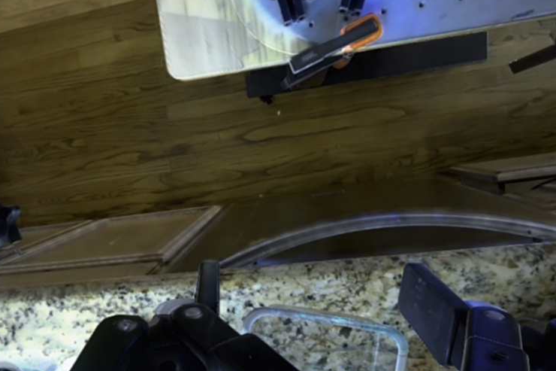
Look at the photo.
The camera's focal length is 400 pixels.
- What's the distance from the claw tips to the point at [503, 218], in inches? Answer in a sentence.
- From the fingertips, the distance to the point at [503, 218] comes to 17.6 in.
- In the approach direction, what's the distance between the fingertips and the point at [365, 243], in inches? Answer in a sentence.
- The approach depth from the fingertips to the point at [365, 243] is about 15.4 in.
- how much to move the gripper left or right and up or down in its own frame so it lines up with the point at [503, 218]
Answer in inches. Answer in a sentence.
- To center the point at [503, 218] on the tool axis, the gripper moves 12.0 in to the right and 3.0 in down.
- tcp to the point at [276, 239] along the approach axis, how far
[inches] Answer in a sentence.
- For the fingertips to be even with the point at [276, 239], the arm must advance 14.3 in.
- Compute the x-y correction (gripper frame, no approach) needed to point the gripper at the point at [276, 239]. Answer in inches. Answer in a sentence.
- The alignment correction needed for the point at [276, 239] in the end effector's frame is 1.3 in to the right and 4.8 in down.
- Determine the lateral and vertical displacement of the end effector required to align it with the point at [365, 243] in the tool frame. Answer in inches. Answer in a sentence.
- The alignment correction needed for the point at [365, 243] in the tool frame is 6.5 in to the right and 5.4 in down.
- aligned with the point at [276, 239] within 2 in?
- No.
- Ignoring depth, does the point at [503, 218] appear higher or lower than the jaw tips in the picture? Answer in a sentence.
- In the picture, the point at [503, 218] appears higher than the jaw tips.
